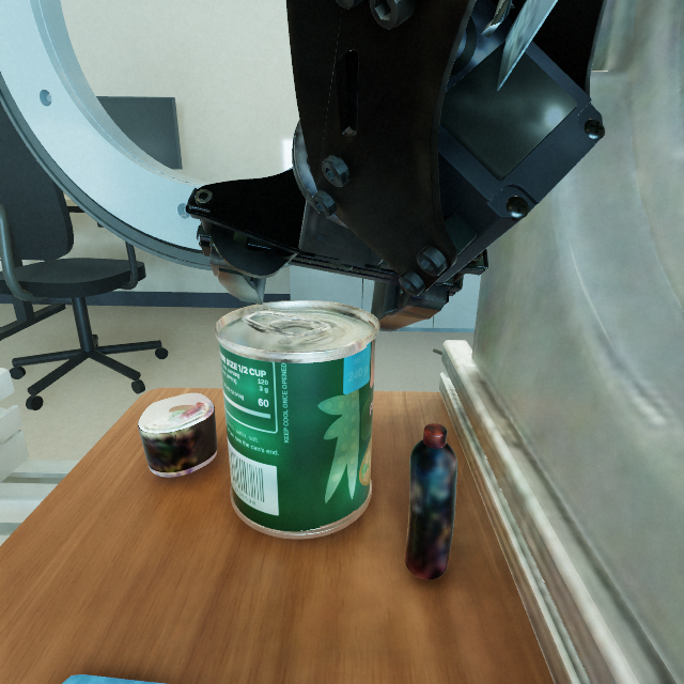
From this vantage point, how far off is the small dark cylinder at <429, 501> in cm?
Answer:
16.0
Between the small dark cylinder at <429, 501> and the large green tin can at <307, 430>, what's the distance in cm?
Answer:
5.0
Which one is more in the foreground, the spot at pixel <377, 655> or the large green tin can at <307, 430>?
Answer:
spot at pixel <377, 655>
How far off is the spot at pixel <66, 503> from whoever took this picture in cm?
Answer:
20.9
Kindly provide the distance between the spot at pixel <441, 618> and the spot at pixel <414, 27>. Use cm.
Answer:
17.0
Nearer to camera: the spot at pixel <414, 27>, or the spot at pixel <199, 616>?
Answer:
spot at pixel <414, 27>
